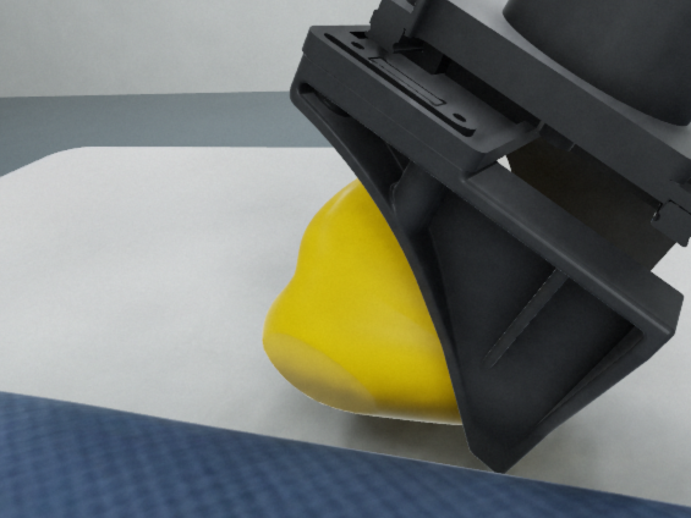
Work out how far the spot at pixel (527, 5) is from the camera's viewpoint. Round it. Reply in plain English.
It's about 14 cm away.

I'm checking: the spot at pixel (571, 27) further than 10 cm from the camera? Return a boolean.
True

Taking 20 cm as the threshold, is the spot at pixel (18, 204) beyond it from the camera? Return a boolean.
True

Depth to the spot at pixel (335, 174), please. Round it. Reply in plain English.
That's 47 cm.

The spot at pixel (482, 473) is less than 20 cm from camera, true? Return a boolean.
True

